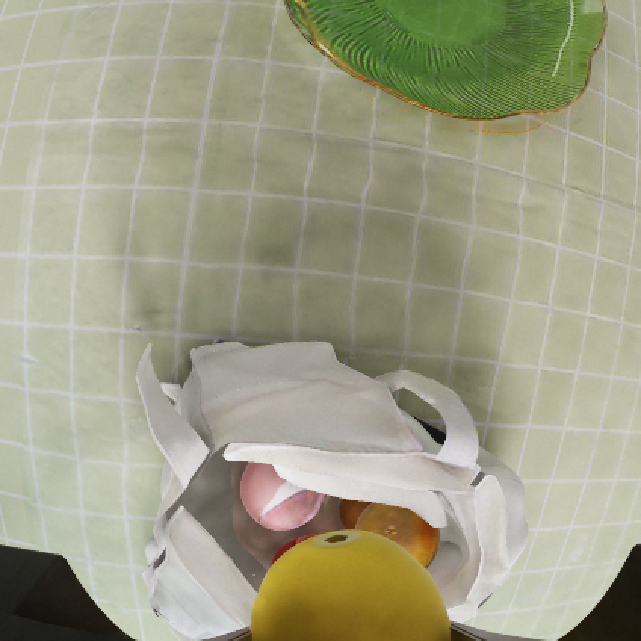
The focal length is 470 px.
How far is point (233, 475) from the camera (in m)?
0.271
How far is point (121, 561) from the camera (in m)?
0.324
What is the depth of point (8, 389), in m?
0.281
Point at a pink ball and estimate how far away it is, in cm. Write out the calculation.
Pixel: (295, 502)
Endpoints: (241, 480), (309, 519)
Apparent size = √((309 − 241)² + (519 − 480)²) = 78 px
Actual size ≈ 4.2 cm
Depth = focal length × actual size / apparent size = 470 × 4.2 / 78 = 25.3 cm
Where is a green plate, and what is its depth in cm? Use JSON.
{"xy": [430, 35], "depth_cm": 25.3}
